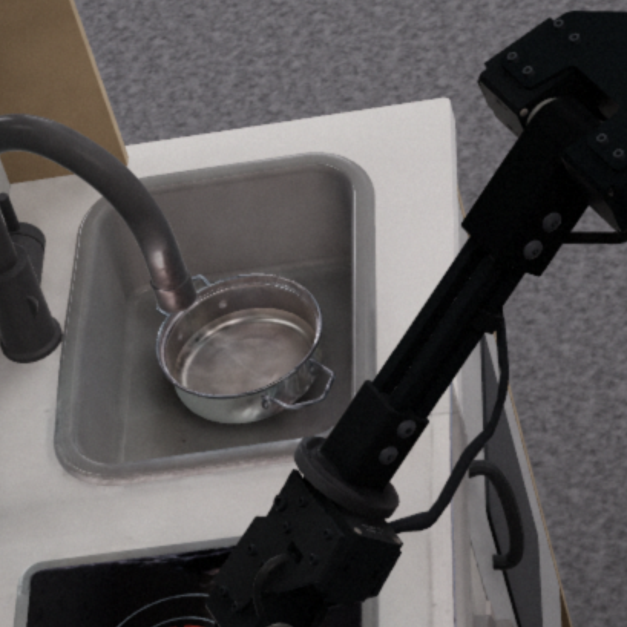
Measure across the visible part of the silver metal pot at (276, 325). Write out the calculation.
Actual size ≈ 10.0 cm
Edge pixels: (158, 362), (323, 327)
Apparent size = √((323 − 158)² + (362 − 327)²) = 169 px
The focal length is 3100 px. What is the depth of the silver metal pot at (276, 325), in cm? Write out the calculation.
Distance = focal length × actual size / apparent size = 3100 × 10.0 / 169 = 183.4 cm
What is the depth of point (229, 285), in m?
1.861
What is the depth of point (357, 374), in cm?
172.1
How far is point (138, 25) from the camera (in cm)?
305.6
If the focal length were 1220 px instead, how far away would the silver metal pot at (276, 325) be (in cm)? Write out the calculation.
Distance = focal length × actual size / apparent size = 1220 × 10.0 / 169 = 72.2 cm
